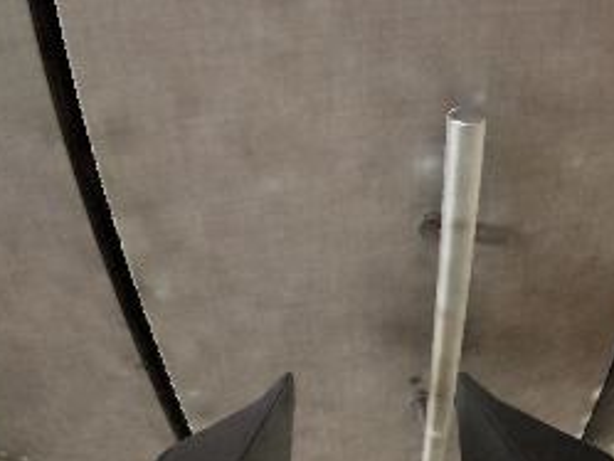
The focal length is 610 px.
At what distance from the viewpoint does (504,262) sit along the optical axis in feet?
0.702

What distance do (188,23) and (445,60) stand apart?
7.1cm

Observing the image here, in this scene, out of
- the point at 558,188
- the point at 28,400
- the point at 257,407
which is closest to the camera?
the point at 257,407

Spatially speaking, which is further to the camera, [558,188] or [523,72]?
[558,188]

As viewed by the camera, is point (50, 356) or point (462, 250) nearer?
point (462, 250)

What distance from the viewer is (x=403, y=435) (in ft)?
0.892

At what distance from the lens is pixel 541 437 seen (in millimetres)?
130

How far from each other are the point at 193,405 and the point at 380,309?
86mm

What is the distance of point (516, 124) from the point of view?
179 millimetres

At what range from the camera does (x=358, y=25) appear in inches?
6.08

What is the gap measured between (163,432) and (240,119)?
154mm

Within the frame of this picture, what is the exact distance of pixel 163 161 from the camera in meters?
0.170

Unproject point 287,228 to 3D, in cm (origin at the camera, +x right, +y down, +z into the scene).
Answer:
(-0.6, -0.1, 19.1)

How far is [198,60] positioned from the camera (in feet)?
0.505

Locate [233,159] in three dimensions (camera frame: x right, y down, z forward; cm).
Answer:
(-2.1, -2.0, 17.3)

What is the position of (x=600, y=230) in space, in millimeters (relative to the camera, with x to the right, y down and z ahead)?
(111, 0, 212)

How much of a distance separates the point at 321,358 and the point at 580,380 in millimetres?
137

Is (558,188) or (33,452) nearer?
(558,188)

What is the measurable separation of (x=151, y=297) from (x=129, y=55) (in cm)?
8.4

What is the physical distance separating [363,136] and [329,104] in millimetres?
15

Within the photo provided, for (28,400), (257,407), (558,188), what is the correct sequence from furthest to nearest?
(28,400)
(558,188)
(257,407)

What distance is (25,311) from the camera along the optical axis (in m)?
0.201

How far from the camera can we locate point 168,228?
0.604 ft
